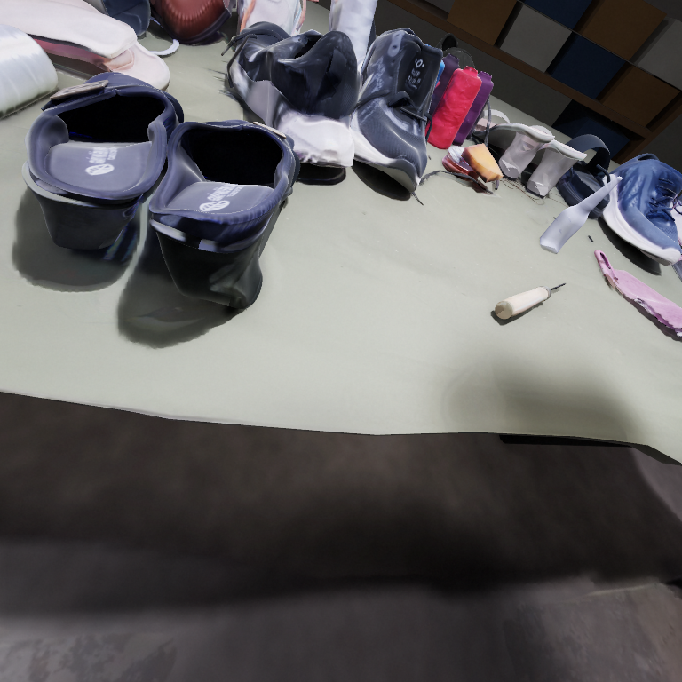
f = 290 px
What's the depth of the navy blue slipper at <219, 176> in this frame, in inches? Leave out the unit. 10.1
Range to the blue sneakers at <640, 183>, in inches? Leave out the unit. 19.4
Can you tell how far the red thread cone at <445, 111> is from the camera, in inches? Leave out the unit. 17.7
Camera distance of the dark sneaker at <386, 95>, in inches? Leave out the unit. 13.1
Give the depth of the awl at <544, 292> relative to the camera. (in inches) Leave out the unit. 12.2
ok so point <563, 34> and point <67, 202>, which one is further away from the camera in this shot point <563, 34>
Distance of point <654, 315> from the lens, in inches? Leave out the unit. 14.8
From the camera, how far is point <355, 65>, in inches? Leave out the unit. 9.8
